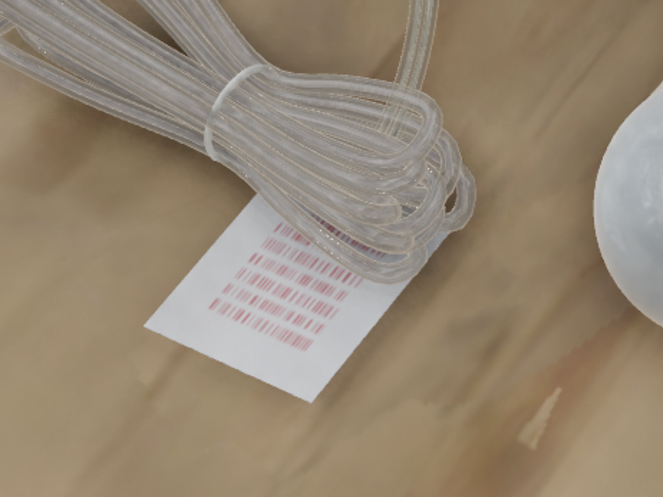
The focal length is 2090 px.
From the camera, how far is the bundled clear lamp cord seen at <327, 214>?
Answer: 474 millimeters
What depth does the camera see the spot at pixel <502, 86> at?
Answer: 517 millimeters
Give me the depth of the spot at pixel <382, 76>.
Answer: 524 millimeters
how far apart the bundled clear lamp cord seen at <327, 214> and the spot at pixel <472, 487>
Answer: 70 millimeters
Give the depth of the spot at pixel <128, 230> relative to the camera.
Answer: 513 millimeters
How far are the spot at pixel <128, 230> and the spot at pixel <642, 342> from each other?
Answer: 129 millimeters
Tell me the distance from the viewpoint to the spot at pixel <203, 256>.
Answer: 504 millimeters
Can you tell how far the spot at pixel <50, 367> is from the camera?
Answer: 497 millimeters
